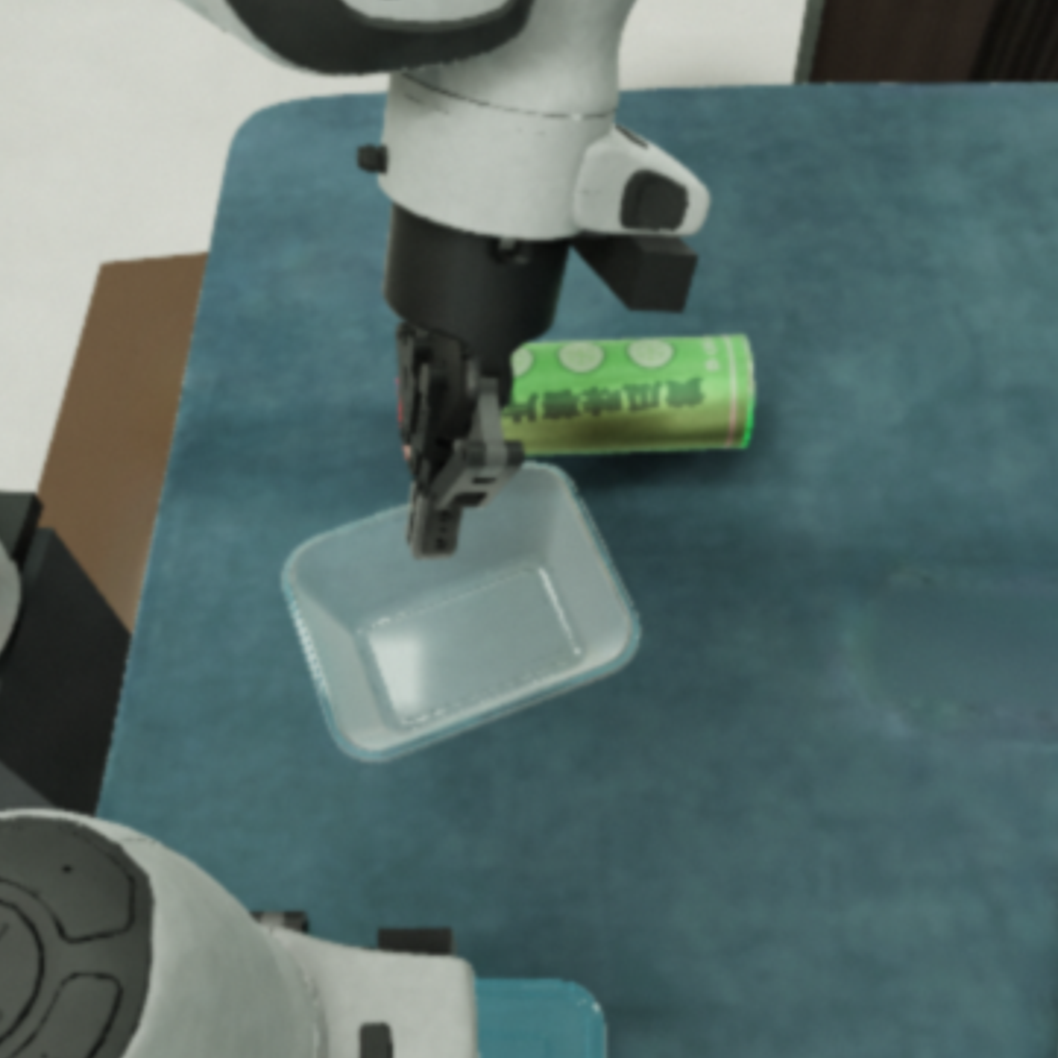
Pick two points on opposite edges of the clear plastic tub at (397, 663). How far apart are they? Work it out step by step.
Real size ≈ 14.6 cm
Edges: (308, 665), (606, 553)
Apparent size = √((606 - 308)² + (665 - 553)²) = 318 px
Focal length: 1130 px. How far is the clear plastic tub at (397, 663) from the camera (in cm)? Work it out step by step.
Depth = focal length · real size / apparent size = 1130 · 14.6 / 318 = 51.9 cm
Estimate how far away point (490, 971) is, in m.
0.554
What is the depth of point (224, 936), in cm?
24.9
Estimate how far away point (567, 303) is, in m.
0.766
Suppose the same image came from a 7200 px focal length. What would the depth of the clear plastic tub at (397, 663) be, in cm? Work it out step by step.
Depth = focal length · real size / apparent size = 7200 · 14.6 / 318 = 330.6 cm
